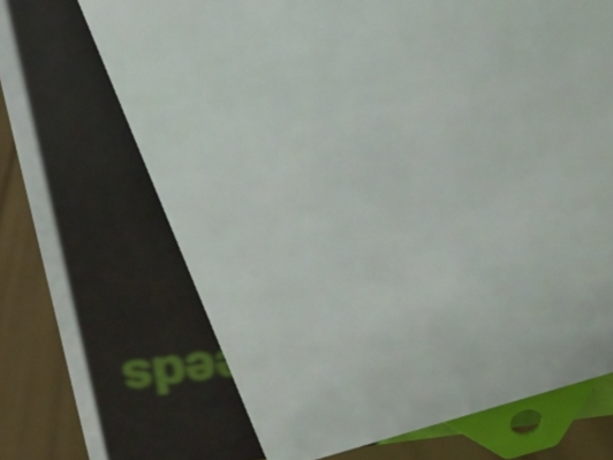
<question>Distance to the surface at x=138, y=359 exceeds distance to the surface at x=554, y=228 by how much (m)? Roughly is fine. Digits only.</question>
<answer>0.03</answer>
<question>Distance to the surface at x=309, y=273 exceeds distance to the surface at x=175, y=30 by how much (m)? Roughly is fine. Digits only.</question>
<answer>0.02</answer>
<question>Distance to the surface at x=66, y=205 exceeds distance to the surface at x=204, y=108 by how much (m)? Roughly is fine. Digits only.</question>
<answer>0.03</answer>
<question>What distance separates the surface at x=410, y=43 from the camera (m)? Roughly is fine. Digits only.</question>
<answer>0.13</answer>
